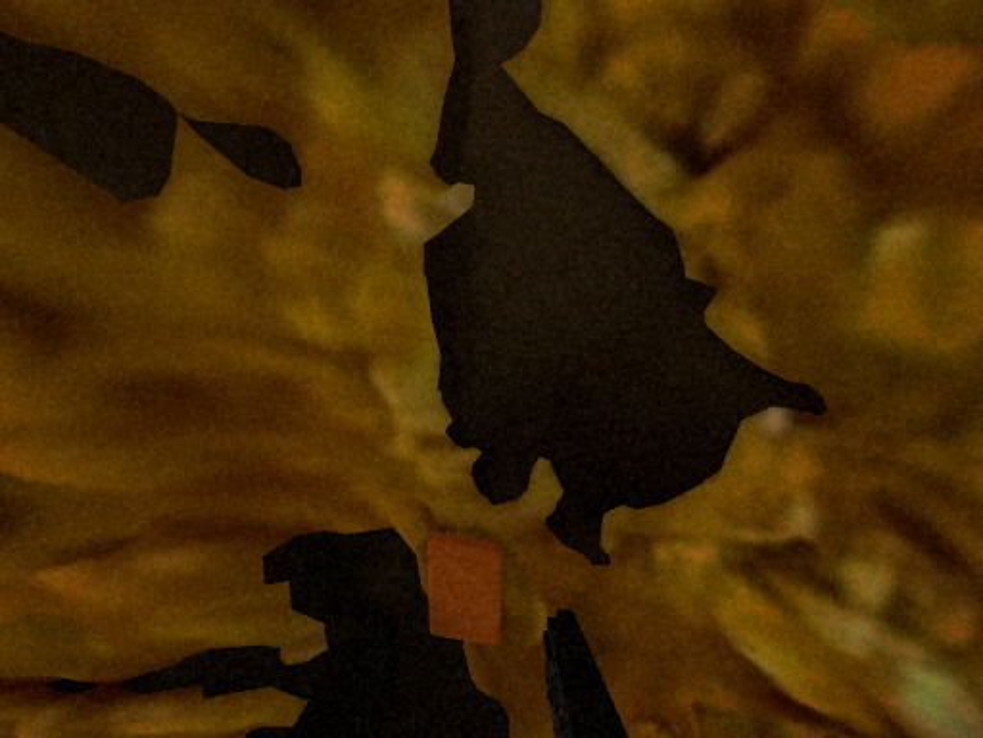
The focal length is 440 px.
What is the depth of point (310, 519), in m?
0.109
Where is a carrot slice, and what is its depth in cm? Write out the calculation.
Position in the image: (452, 569)
Endpoints: (428, 588), (501, 588)
Size in pixels = 501 − 428 = 73 px
Real size ≈ 1.9 cm
Depth = focal length × real size / size in pixels = 440 × 1.9 / 73 = 11.5 cm
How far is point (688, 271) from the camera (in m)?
0.092
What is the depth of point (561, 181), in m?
0.098
